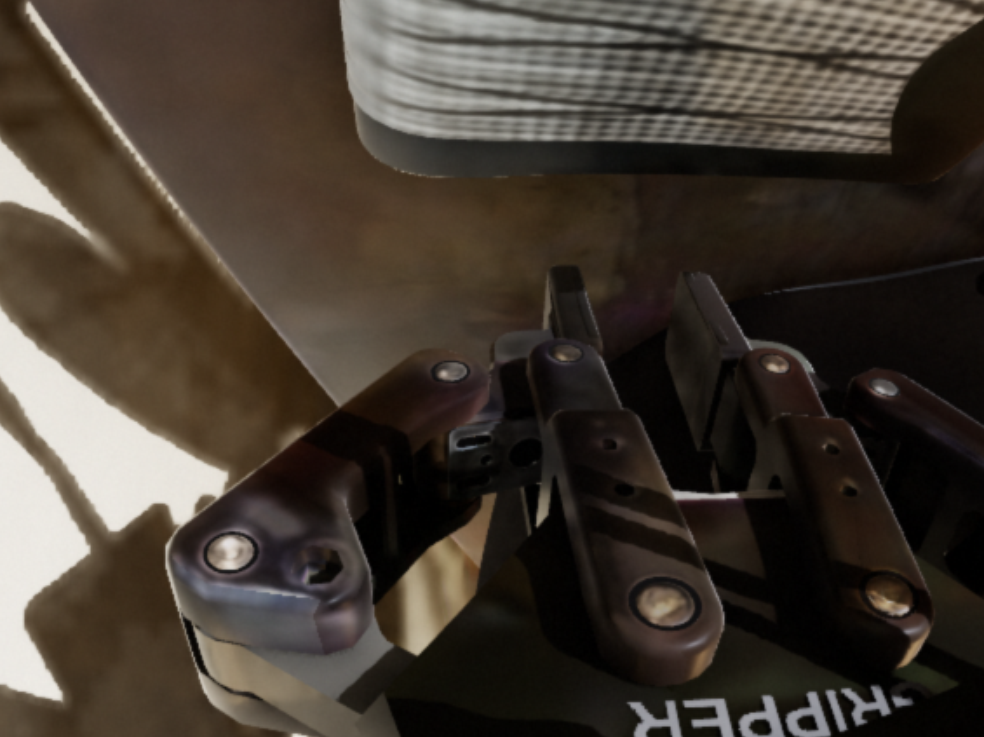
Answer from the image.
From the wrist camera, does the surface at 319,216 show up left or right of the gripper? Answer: left
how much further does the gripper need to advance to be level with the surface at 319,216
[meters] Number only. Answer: 0.020
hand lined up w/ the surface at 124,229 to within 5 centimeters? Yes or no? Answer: no
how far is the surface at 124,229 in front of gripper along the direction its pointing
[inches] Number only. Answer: 1.3
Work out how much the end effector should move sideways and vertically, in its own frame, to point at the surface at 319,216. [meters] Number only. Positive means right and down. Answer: -0.069, -0.015
